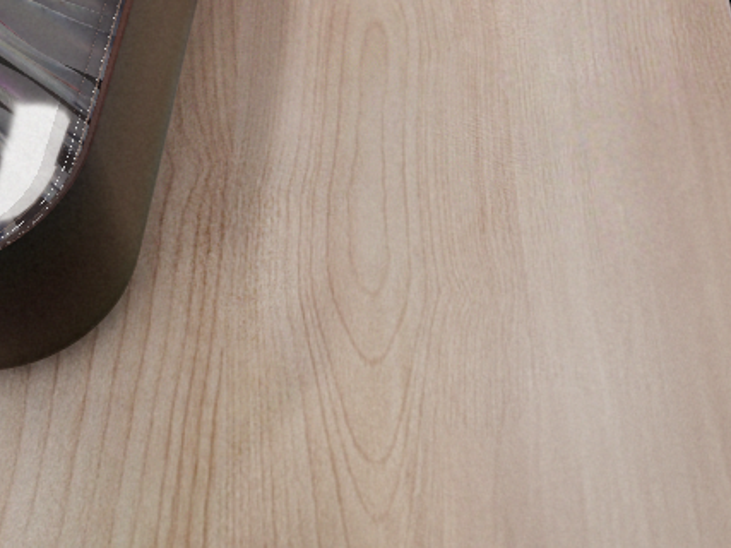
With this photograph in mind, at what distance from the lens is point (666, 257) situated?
0.939 feet

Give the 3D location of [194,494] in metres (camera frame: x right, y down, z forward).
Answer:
(-0.047, 0.060, 0.251)

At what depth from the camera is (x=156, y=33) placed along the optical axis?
0.892 feet

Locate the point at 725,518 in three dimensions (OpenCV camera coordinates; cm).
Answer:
(9.7, 6.6, 25.2)

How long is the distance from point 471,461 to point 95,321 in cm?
11.5

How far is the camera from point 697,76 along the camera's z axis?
1.039 ft

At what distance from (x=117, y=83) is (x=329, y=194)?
0.08m

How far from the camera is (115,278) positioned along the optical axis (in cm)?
26.4

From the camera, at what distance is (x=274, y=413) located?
0.859ft

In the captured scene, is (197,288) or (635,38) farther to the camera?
(635,38)

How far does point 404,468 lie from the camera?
256 mm

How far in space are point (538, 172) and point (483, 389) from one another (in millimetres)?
77

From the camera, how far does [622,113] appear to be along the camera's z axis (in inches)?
12.18

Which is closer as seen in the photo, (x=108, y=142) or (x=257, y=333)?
(x=108, y=142)

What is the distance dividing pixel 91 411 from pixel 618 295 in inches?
6.24

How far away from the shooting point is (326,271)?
282 millimetres

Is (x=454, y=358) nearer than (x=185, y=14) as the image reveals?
Yes
